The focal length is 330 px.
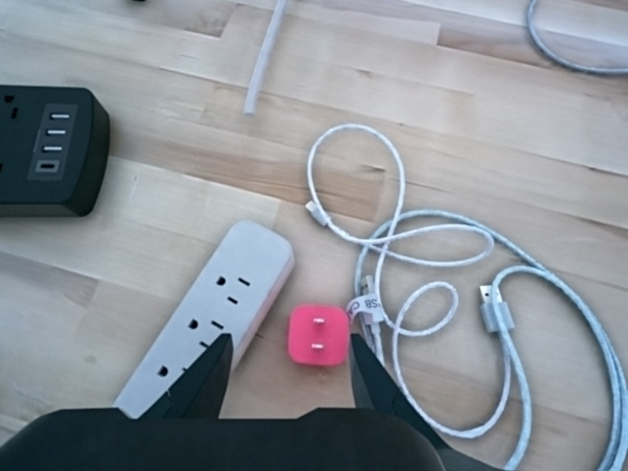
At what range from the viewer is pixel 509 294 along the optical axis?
233 mm

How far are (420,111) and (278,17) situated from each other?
5.89 inches

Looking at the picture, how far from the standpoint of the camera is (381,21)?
1.027 feet

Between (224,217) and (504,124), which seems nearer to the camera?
(224,217)

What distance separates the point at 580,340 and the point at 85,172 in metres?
0.36

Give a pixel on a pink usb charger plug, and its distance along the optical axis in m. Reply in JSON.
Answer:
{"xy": [329, 325], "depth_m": 0.189}

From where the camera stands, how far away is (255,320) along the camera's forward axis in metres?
0.20

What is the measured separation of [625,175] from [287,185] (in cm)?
26.7

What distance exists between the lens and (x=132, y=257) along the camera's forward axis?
239 millimetres

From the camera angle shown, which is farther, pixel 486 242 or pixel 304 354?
pixel 486 242

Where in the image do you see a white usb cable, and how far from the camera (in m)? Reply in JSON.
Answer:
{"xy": [314, 209], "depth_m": 0.244}

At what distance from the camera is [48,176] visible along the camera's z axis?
226 millimetres

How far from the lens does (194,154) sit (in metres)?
0.27

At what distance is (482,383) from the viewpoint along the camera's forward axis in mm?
215

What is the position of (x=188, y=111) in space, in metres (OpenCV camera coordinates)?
(-0.105, -0.103, 0.279)

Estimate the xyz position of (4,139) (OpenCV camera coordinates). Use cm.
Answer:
(-21.4, -6.6, 23.1)

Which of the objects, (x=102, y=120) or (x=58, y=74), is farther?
(x=58, y=74)

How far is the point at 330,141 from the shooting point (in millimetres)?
271

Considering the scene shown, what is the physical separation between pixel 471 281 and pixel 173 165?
239mm
